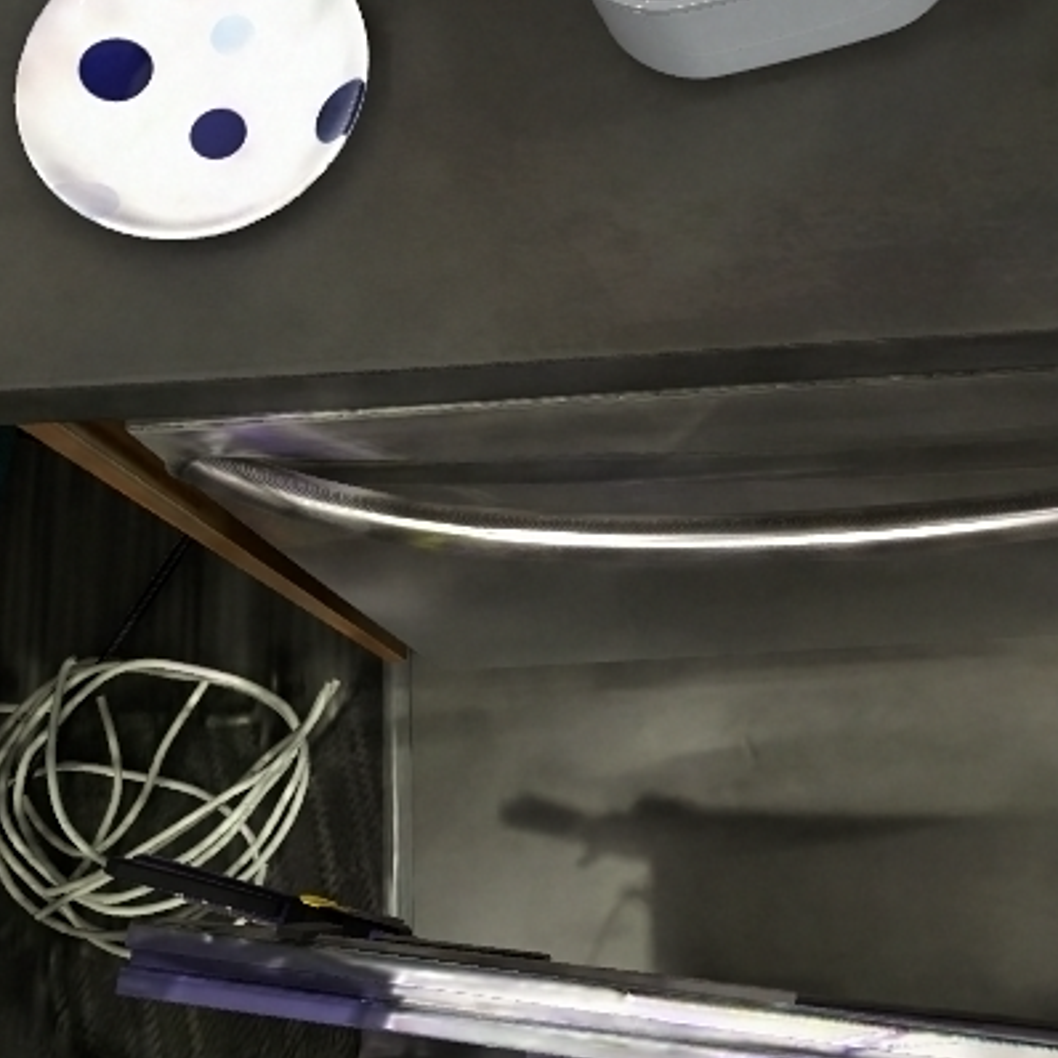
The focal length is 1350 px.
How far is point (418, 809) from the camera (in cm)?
130.7
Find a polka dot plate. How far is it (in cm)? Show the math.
Position in the image: (123, 120)
Edges: (16, 79), (366, 79)
Size in the image = 366 − 16 = 350 px
Real size ≈ 13.9 cm
Depth = focal length × real size ÷ size in the image = 1350 × 13.9 ÷ 350 = 53.6 cm
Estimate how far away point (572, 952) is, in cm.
126.1
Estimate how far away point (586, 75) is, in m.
0.532
